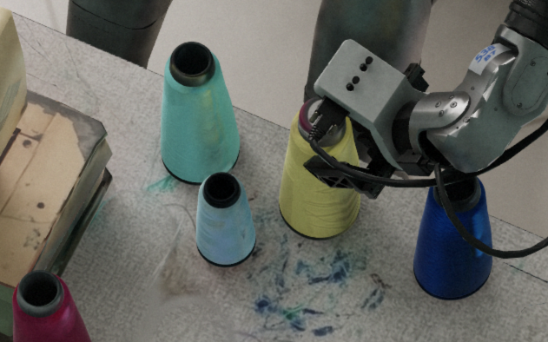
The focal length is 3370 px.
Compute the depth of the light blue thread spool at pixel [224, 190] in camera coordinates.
2.79m
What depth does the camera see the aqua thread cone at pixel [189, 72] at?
2.80m
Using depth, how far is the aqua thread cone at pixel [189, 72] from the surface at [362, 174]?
0.26m
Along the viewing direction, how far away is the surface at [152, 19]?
3.10m
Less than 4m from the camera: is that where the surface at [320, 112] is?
Yes
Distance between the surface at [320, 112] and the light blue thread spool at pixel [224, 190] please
0.20m
